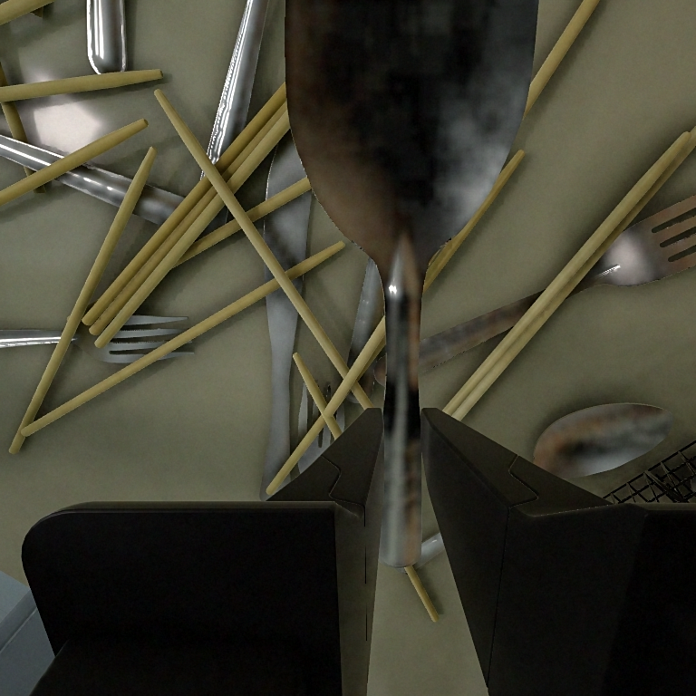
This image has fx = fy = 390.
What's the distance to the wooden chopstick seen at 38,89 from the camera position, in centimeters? 15.8 centimeters
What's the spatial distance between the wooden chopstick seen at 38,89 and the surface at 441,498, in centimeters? 21.2 centimeters
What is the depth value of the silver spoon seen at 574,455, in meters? 0.206 meters
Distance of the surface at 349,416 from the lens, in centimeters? 21.2 centimeters
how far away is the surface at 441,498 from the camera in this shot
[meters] 0.085 meters
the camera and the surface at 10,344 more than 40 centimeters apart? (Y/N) N
